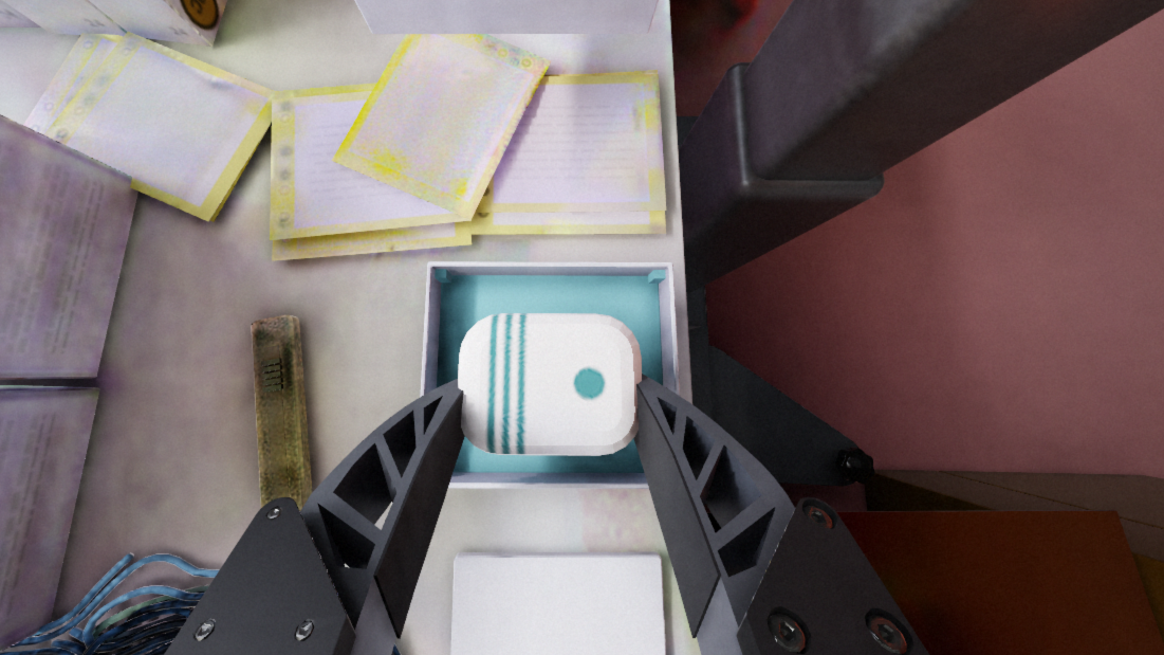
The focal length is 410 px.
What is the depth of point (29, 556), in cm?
16.8
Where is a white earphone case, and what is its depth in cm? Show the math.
Location: (527, 371)
Endpoints: (457, 383), (636, 385)
Apparent span = sqrt((636 - 457)**2 + (385 - 383)**2) = 179 px
Actual span ~ 5.6 cm
Distance from the camera = focal length * actual span / apparent span = 410 * 5.6 / 179 = 12.8 cm
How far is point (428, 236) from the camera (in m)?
0.20
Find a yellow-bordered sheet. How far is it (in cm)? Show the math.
Location: (191, 121)
Endpoints: (129, 175), (199, 60)
Apparent span = sqrt((199 - 129)**2 + (175 - 60)**2) = 135 px
Actual span ~ 7.1 cm
Distance from the camera = focal length * actual span / apparent span = 410 * 7.1 / 135 = 21.6 cm
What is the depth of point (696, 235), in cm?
42.1
